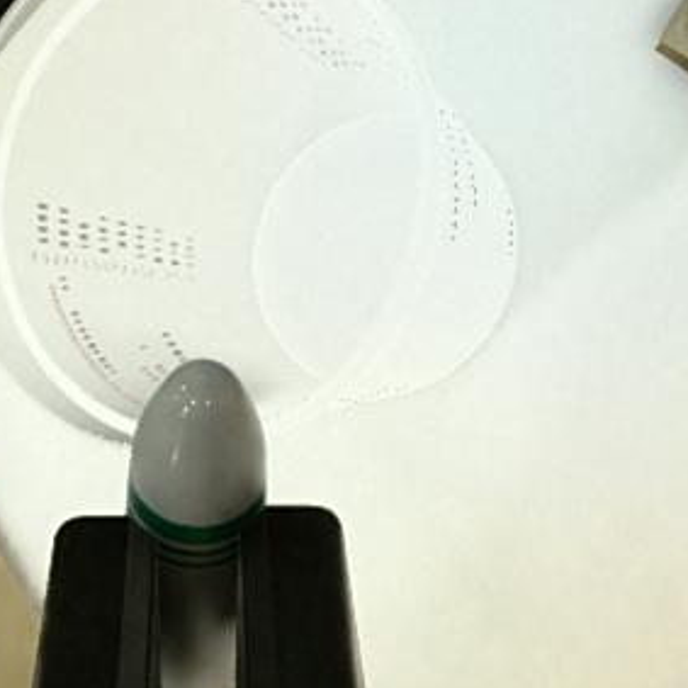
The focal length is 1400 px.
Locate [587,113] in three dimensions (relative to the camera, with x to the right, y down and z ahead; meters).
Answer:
(0.054, -0.051, 0.333)

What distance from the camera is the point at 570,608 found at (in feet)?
1.071

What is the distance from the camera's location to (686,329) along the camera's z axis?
0.322 metres

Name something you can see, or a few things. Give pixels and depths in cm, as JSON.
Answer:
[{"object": "clear cup", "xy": [288, 181], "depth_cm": 35.6}]

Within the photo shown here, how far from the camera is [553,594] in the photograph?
0.328m

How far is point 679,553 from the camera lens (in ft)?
1.045

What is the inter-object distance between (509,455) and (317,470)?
0.160 ft

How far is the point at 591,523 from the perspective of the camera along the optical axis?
326mm

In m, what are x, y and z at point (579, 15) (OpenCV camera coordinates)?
(0.052, -0.073, 0.335)

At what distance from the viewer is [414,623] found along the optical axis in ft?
1.114

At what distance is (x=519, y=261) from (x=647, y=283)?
3.0 cm

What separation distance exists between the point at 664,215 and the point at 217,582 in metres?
0.243

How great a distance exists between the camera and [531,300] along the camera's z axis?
1.098ft

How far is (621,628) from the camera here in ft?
1.056
